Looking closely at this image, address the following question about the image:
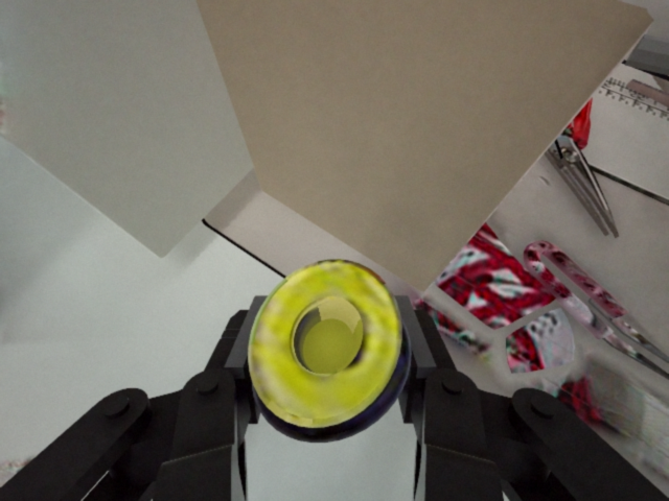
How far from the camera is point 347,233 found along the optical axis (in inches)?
7.13

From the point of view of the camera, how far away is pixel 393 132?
0.329ft

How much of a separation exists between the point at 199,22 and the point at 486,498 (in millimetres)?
152

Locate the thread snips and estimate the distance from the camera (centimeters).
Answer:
[536,247], 18.5 centimeters

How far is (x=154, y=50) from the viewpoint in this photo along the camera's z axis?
104 millimetres

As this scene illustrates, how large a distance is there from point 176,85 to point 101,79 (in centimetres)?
2.6

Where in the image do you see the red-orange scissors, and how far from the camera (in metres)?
(574, 167), 0.210 metres

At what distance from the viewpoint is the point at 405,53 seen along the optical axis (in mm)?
78

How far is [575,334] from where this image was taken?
0.18m

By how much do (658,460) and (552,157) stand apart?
0.18 m

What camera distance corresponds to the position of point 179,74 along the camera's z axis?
0.380 ft

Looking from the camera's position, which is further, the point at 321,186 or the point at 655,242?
the point at 655,242

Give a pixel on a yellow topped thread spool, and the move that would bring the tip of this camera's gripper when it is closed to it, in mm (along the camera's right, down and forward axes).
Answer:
(323, 343), offset (-2, 0, -24)

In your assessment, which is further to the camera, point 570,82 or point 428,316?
point 428,316

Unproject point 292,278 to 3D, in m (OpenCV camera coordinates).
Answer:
(-0.010, 0.006, 0.073)

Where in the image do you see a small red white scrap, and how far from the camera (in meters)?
(552, 340), 0.172 meters

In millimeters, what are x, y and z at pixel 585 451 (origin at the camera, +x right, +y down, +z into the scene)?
(49, 39, 62)

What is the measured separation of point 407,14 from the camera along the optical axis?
0.07 metres

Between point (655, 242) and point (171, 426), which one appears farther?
point (655, 242)

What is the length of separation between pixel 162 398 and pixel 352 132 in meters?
0.10

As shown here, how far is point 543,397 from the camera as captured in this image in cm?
7.2
